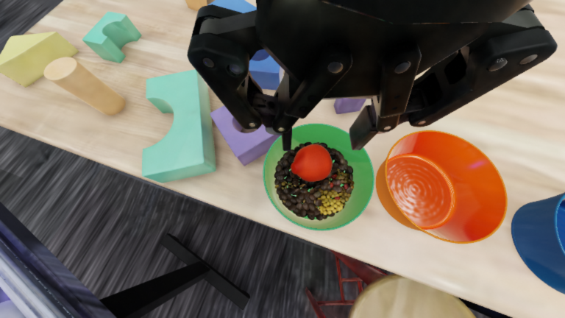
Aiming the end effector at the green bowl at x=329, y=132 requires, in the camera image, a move up.
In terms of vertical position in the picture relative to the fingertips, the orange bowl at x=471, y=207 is further down.
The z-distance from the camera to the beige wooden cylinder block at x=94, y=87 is 25.0 centimetres.
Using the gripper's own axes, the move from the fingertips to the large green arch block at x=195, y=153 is 14.2 centimetres to the left, 1.1 centimetres up and 5.0 centimetres forward.
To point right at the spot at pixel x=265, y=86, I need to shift 6.4 centimetres to the left and 14.0 centimetres up.
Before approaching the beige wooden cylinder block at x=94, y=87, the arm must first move 29.3 centimetres to the left and 10.6 centimetres up.
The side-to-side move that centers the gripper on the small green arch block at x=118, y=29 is 33.1 centimetres to the left.
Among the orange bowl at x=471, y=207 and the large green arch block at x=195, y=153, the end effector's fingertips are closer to the large green arch block.
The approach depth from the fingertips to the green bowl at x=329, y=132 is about 4.5 centimetres.
